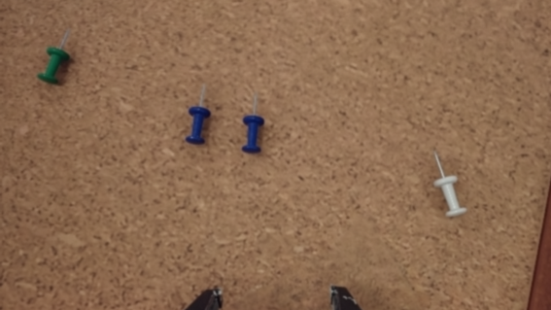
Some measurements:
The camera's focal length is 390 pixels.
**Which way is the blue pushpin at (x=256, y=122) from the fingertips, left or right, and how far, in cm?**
1.1cm to the left or so.

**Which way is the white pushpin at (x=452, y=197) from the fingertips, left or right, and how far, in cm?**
5.6cm to the right or so.

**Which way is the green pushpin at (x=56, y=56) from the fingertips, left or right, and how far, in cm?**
8.7cm to the left or so.

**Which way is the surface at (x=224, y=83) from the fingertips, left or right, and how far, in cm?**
2.4cm to the left or so.

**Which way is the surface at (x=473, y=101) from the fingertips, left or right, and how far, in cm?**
7.1cm to the right or so.

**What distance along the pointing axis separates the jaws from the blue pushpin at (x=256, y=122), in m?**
Roughly 0.058m.

